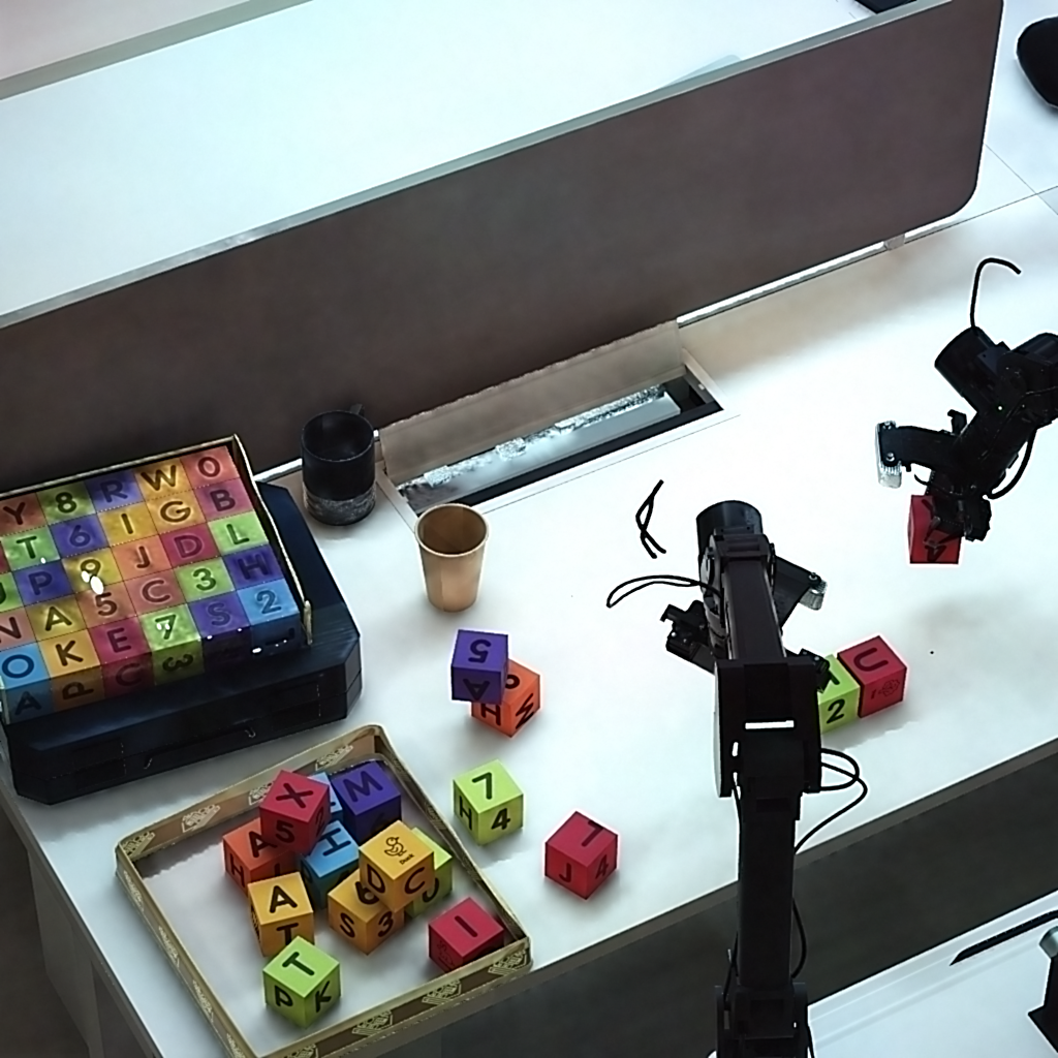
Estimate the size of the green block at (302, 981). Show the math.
Actual size ≈ 7.3 cm
Edge pixels: (275, 1009), (329, 955)
Size in the image = sqrt((329 - 275)^2 + (1009 - 955)^2) = 76 px
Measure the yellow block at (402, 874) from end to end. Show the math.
Actual size ≈ 7.0 cm
Edge pixels: (375, 836), (418, 896)
Size in the image = sqrt((418 - 375)^2 + (896 - 836)^2) = 74 px
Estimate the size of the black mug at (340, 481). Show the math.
Actual size ≈ 12.2 cm
Edge pixels: (335, 410), (343, 525)
Size in the image = sqrt((343 - 335)^2 + (525 - 410)^2) = 115 px
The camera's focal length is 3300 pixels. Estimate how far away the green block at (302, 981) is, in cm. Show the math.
Depth = focal length * actual size / size in the image = 3300 * 7.3 / 76 = 317.0 cm
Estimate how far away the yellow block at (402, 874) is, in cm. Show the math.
Depth = focal length * actual size / size in the image = 3300 * 7.0 / 74 = 312.2 cm
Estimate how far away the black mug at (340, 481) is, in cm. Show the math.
Depth = focal length * actual size / size in the image = 3300 * 12.2 / 115 = 350.1 cm
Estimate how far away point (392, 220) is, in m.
3.349
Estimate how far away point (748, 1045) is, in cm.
292.7
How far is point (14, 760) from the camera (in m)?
3.169
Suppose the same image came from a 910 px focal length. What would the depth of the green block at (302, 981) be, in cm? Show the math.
Depth = focal length * actual size / size in the image = 910 * 7.3 / 76 = 87.4 cm
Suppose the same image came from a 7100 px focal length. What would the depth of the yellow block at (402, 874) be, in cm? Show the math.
Depth = focal length * actual size / size in the image = 7100 * 7.0 / 74 = 671.6 cm
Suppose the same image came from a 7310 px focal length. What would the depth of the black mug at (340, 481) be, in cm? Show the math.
Depth = focal length * actual size / size in the image = 7310 * 12.2 / 115 = 775.5 cm
